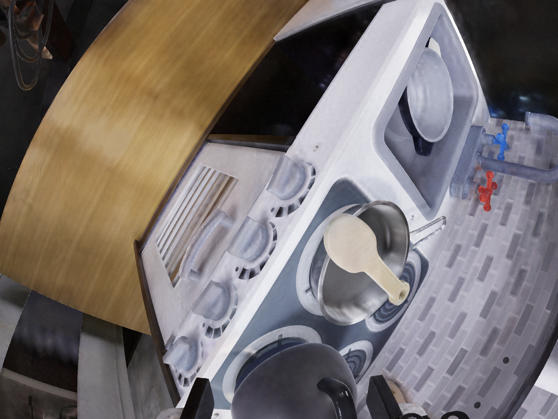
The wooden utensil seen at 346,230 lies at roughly 20.4 centimetres from the camera.
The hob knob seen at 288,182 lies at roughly 26.6 centimetres from the camera.
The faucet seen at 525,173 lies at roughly 27.3 centimetres from the camera.
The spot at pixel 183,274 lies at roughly 31.5 centimetres from the camera.
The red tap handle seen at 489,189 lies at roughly 30.8 centimetres from the camera.
